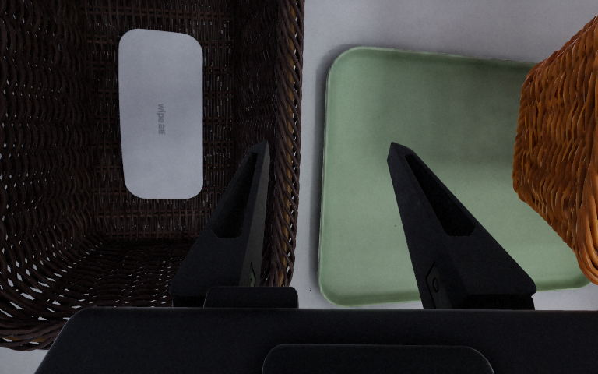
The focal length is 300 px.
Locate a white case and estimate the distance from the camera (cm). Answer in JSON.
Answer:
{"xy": [160, 58], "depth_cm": 22.4}

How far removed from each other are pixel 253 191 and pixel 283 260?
12.4 centimetres

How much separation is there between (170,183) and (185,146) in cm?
3.3

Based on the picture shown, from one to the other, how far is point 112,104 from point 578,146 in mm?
344

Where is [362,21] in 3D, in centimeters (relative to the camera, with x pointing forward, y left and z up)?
(29.1, -6.2, 16.3)

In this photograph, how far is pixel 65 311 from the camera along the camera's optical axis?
19.7cm

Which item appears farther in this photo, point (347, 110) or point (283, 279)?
point (347, 110)

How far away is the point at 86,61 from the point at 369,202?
286 millimetres

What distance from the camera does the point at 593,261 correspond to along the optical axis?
0.175 metres

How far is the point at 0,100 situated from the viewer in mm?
179

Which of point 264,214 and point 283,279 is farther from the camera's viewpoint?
point 283,279

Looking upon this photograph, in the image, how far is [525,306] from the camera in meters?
0.064

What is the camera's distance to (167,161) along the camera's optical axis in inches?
9.27

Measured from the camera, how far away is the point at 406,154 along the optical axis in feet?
0.369

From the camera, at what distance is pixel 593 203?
0.169 meters

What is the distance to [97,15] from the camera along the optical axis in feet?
0.816

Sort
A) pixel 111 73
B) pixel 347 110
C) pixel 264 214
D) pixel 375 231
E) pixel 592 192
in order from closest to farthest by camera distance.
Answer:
pixel 264 214 < pixel 592 192 < pixel 111 73 < pixel 347 110 < pixel 375 231

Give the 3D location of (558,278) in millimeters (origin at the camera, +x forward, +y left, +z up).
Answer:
(385, -338, -119)
